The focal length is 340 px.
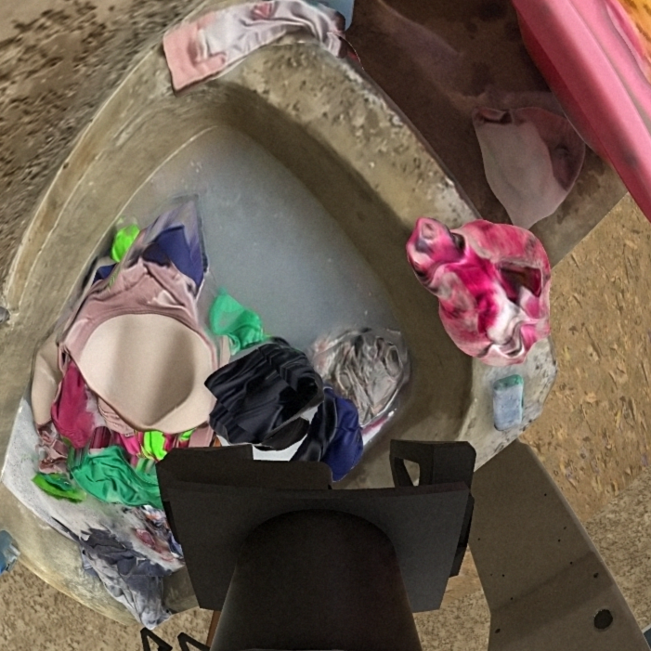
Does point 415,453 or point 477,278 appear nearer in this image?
point 415,453

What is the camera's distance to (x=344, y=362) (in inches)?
14.67

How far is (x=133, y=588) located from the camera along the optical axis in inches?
20.09

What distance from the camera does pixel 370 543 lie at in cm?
8.7

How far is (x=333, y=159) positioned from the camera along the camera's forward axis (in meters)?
0.256

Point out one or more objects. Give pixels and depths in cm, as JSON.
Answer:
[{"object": "black garment", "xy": [275, 377], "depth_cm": 33.3}, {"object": "navy garment", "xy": [182, 233], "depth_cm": 31.4}, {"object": "grey garment", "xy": [129, 579], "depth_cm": 51.4}, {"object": "grey cloth", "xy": [372, 388], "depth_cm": 37.5}, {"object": "pale pink cloth", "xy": [219, 36], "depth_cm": 20.7}]

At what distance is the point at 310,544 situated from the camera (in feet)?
0.266

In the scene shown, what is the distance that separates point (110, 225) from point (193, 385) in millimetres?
204

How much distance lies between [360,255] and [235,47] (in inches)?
9.06

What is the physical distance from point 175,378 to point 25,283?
216 millimetres

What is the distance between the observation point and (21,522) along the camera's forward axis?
19.33 inches

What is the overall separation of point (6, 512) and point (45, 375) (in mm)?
508

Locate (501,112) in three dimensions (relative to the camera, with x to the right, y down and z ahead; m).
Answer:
(0.209, -0.256, 0.319)

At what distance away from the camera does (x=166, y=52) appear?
21.1 cm

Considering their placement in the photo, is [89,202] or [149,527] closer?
[89,202]

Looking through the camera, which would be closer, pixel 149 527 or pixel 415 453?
pixel 415 453

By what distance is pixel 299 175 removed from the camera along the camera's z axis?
30.5 cm

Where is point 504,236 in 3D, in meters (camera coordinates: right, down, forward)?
(0.141, -0.071, 0.241)
